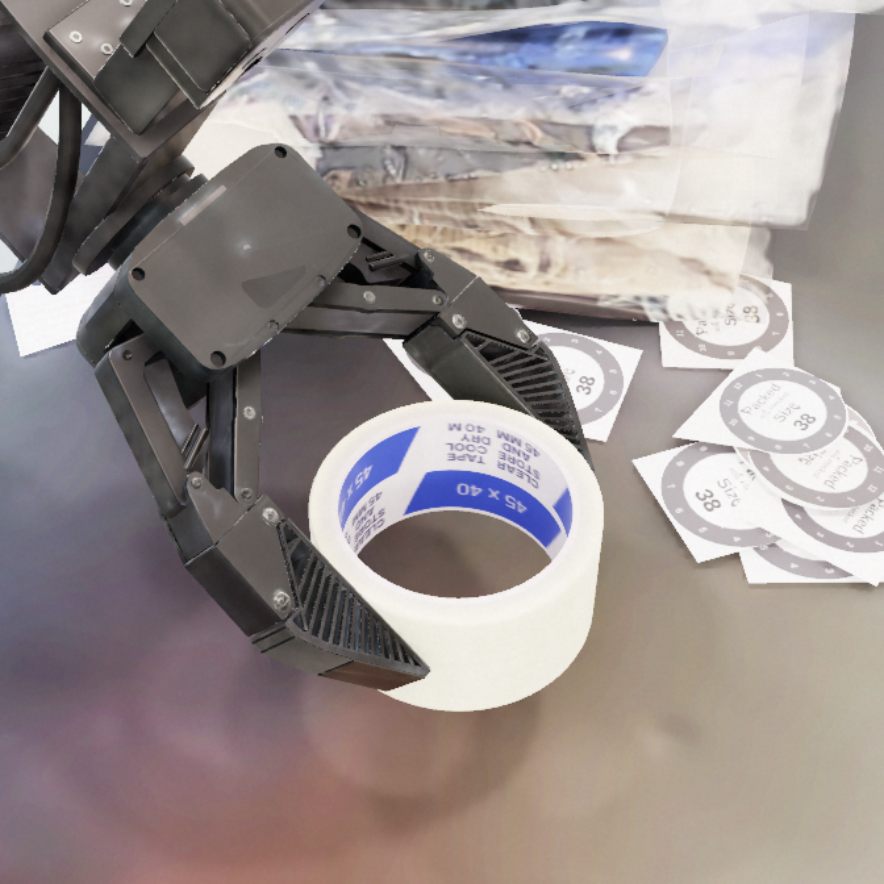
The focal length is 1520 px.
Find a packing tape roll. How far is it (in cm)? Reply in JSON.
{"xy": [512, 629], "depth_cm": 45.0}
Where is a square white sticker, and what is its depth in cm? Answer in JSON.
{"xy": [717, 338], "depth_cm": 63.5}
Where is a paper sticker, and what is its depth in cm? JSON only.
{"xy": [684, 487], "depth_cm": 58.6}
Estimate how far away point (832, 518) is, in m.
0.568
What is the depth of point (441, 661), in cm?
46.0
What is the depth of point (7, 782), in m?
0.537
